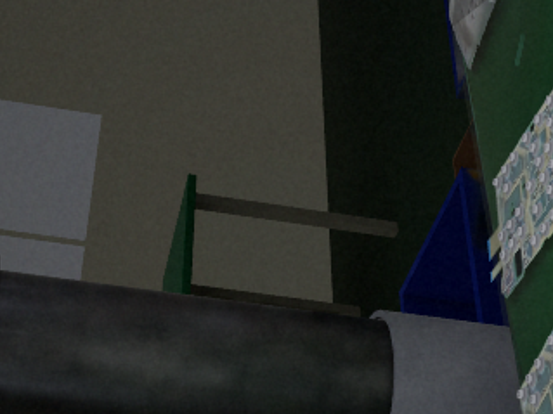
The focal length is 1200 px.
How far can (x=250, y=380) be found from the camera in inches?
42.95

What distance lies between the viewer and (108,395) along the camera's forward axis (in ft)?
3.511

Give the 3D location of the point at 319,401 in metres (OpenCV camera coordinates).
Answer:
(0.040, 0.178, 1.100)

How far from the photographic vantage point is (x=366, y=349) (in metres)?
1.129

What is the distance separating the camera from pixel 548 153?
3.188 ft

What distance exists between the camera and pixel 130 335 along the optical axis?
1083 millimetres

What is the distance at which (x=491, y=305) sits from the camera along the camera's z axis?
1.977 m

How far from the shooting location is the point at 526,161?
1022 mm

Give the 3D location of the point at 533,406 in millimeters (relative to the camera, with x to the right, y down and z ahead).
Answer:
(199, 154, 931)

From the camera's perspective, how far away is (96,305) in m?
1.096

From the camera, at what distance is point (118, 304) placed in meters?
1.104
